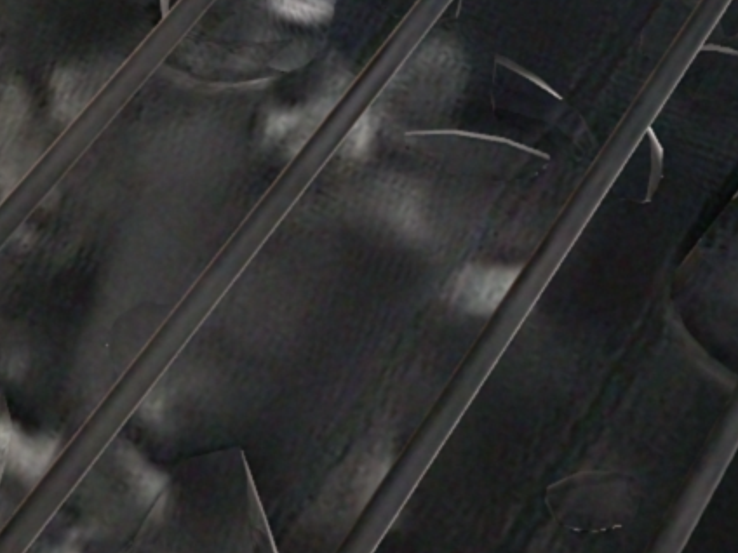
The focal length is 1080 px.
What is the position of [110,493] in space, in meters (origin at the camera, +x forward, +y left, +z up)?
(0.148, 0.035, -0.029)

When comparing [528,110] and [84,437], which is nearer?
[84,437]

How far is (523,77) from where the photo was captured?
0.530ft

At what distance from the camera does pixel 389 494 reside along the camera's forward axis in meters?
0.108

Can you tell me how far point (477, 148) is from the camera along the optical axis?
0.515 feet

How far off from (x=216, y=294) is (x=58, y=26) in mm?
73

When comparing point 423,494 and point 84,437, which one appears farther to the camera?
point 423,494

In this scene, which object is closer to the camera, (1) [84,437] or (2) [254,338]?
(1) [84,437]

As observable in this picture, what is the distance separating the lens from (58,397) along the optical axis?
14.9 centimetres

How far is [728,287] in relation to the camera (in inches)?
5.86

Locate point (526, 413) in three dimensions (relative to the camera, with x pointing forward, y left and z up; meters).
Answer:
(0.149, -0.021, -0.019)

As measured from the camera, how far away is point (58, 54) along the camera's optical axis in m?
0.163

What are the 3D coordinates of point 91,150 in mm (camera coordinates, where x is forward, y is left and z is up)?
(159, 41, 19)

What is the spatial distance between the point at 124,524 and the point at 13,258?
0.137 feet

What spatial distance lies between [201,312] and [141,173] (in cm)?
5.2

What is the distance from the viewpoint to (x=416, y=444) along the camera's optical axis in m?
0.109

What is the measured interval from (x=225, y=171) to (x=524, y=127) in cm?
4.5

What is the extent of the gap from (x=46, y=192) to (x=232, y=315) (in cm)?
4.0

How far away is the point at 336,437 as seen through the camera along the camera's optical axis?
0.147 meters

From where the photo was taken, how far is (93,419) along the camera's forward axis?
10.7cm

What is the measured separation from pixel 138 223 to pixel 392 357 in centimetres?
4.1
